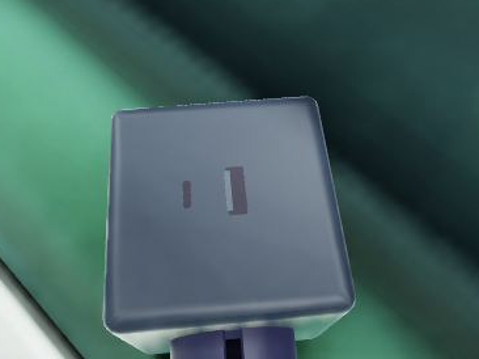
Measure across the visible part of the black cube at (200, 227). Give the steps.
Physical size: about 5.6 cm
Edge pixels: (106, 227), (342, 227)
Apparent size = 342 - 106 = 236 px
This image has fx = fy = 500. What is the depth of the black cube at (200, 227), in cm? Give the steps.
Depth = focal length * physical size / apparent size = 500 * 5.6 / 236 = 11.9 cm
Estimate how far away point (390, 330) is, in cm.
16.0
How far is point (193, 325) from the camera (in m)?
0.109
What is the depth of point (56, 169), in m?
0.187
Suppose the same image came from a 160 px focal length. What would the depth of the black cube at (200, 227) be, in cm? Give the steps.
Depth = focal length * physical size / apparent size = 160 * 5.6 / 236 = 3.8 cm
